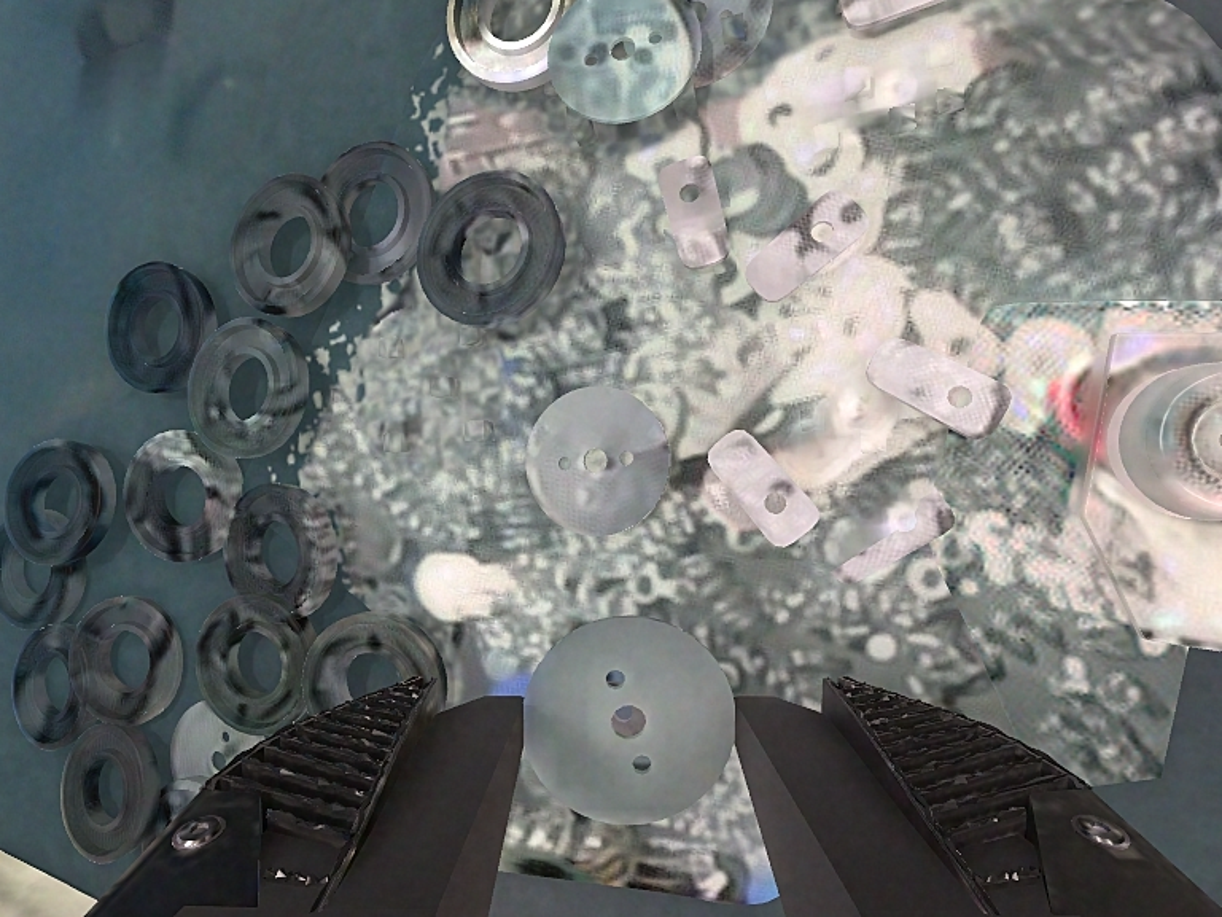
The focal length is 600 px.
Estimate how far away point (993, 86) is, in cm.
15.4
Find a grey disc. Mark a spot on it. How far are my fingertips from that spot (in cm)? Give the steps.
Where the fingertips would meet: at (628, 706), depth ≈ 13.1 cm
Grey disc: at (689, 706), depth ≈ 12.4 cm
Ahead = object depth − fingertip depth = 12.4 − 13.1 = -0.7 cm
Right of the fingertips ≈ 1.2 cm
Down from the fingertips ≈ -0.3 cm
Distance = √(ahead² + right² + down²) = √((-0.7)² + 1.2² + (-0.3)²) = 1.4 cm
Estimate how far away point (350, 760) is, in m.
0.089
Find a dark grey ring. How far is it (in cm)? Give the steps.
Location: (521, 190)
Opposite edges: (434, 307), (547, 194)
Size in pixels = √((547 − 434)² + (307 − 194)²) = 160 px
True size ≈ 4.7 cm
Depth = focal length × true size ÷ size in pixels = 600 × 4.7 ÷ 160 = 17.6 cm
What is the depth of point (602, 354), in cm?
18.0
